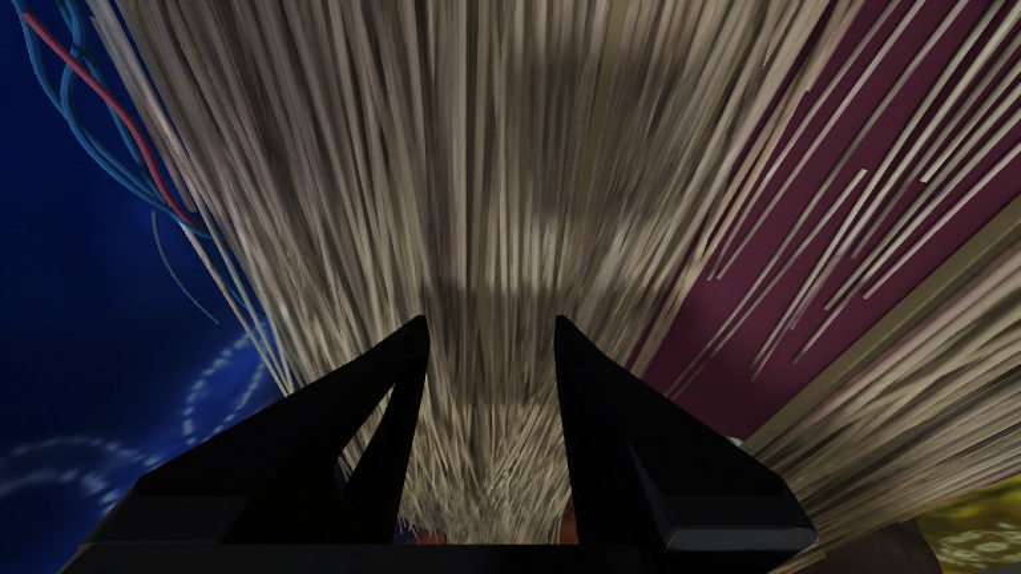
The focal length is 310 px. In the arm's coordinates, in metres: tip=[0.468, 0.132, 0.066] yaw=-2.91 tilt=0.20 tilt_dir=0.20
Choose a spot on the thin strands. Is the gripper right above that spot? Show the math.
Thin strands: pixel (621, 69)
Where the gripper would land: (501, 302)
Gap right in the image ≈ 0.032 m
Gap up in the image ≈ 0.080 m
Image right, in the arm's axes = (cos(yaw), sin(yaw)) = (cos(-2.91), sin(-2.91)) = (-0.973, -0.230)
Image up, in the arm's axes = (-sin(yaw), cos(yaw)) = (0.230, -0.973)
Move = gap right * image right + gap up * image up = 0.032 * (-0.973, -0.230) + 0.080 * (0.230, -0.973) = (-0.013, -0.085) m
New position = tip + move = (0.468, 0.132) + (-0.013, -0.085) = (0.455, 0.047) m
Length of the move = sqrt((-0.013)^2 + (-0.085)^2) = 0.086 m
Lined up (within 0.02 m)? 0.086 >= 0.02, so no
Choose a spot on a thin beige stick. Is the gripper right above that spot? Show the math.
Thin beige stick: pixel (856, 87)
Where the gripper would land: (501, 302)
Gap right in the image ≈ 0.092 m
Gap up in the image ≈ 0.076 m
Image right, in the arm's axes = (cos(yaw), sin(yaw)) = (cos(-2.91), sin(-2.91)) = (-0.973, -0.230)
Image up, in the arm's axes = (-sin(yaw), cos(yaw)) = (0.230, -0.973)
Move = gap right * image right + gap up * image up = 0.092 * (-0.973, -0.230) + 0.076 * (0.230, -0.973) = (-0.072, -0.095) m
New position = tip + move = (0.468, 0.132) + (-0.072, -0.095) = (0.396, 0.037) m
Length of the move = sqrt((-0.072)^2 + (-0.095)^2) = 0.119 m
Lined up (within 0.02 m)? 0.119 >= 0.02, so no
